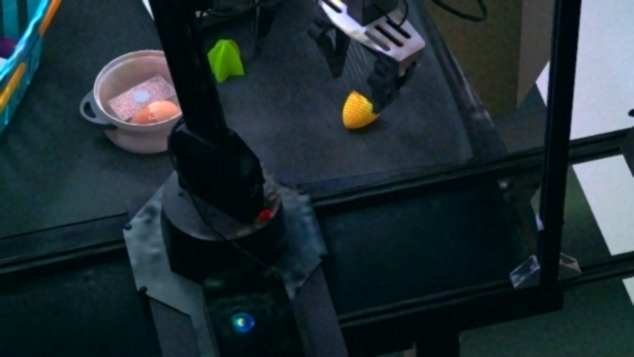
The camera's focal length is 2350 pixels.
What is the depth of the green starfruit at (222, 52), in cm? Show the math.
Physical size ≈ 4.2 cm
Edge pixels: (219, 40), (229, 75)
Apparent size = √((229 - 219)² + (75 - 40)²) = 36 px
Distance from the camera = focal length · physical size / apparent size = 2350 · 4.2 / 36 = 274.2 cm
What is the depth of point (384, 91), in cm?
251.6
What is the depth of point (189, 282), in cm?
244.8
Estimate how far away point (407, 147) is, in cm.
260.2
